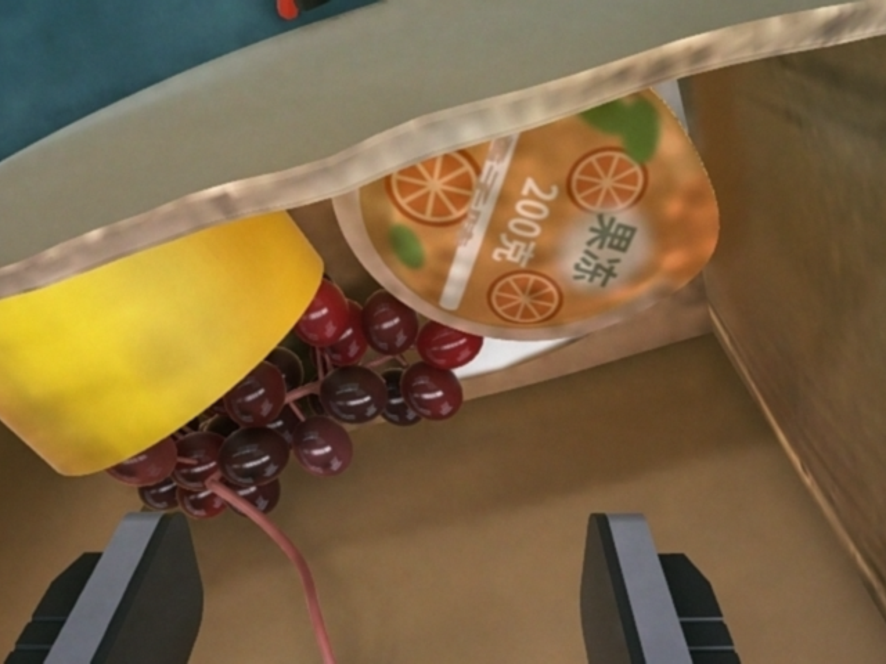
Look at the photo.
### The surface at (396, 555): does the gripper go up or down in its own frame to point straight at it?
down

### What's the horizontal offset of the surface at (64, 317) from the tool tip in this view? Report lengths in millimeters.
73 mm to the left

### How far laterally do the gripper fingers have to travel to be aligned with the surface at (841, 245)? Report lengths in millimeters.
81 mm to the right

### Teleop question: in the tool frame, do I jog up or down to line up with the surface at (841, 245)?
up

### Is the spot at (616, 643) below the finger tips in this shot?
yes

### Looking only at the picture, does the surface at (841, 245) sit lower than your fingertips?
no

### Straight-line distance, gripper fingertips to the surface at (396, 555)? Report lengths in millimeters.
120 mm

